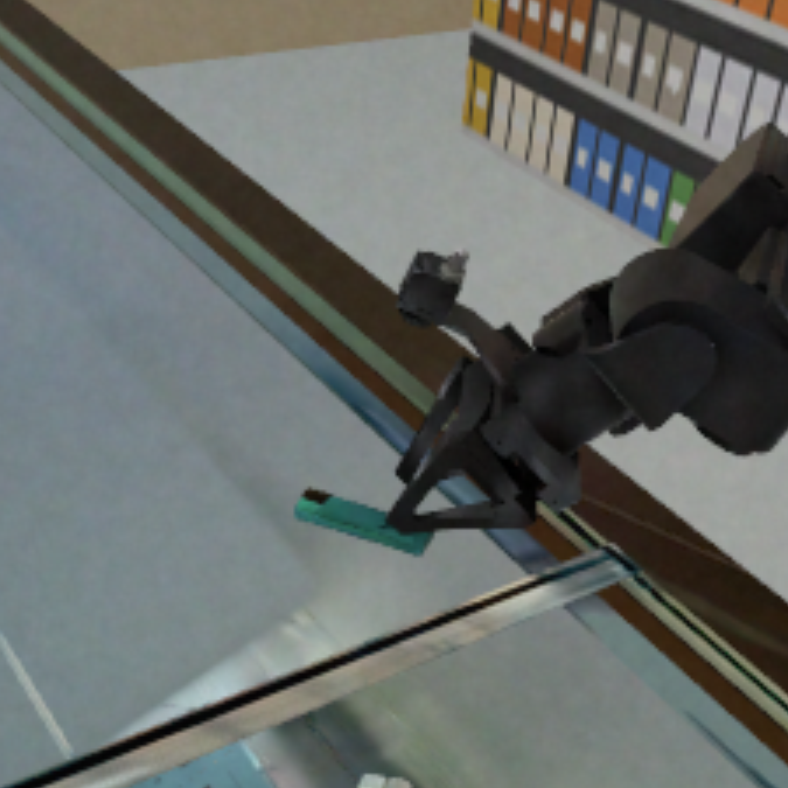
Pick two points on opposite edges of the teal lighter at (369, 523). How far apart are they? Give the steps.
Actual span ≈ 8.2 cm
Edge pixels: (298, 501), (430, 542)
Apparent span = √((430 - 298)² + (542 - 501)²) = 138 px
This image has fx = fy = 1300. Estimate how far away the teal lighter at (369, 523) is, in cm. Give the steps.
Distance from the camera = focal length · actual span / apparent span = 1300 · 8.2 / 138 = 77.2 cm
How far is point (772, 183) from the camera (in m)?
0.752
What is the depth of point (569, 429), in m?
0.656
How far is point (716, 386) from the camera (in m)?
0.637
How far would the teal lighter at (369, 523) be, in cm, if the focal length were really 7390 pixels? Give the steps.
Distance from the camera = focal length · actual span / apparent span = 7390 · 8.2 / 138 = 439.1 cm
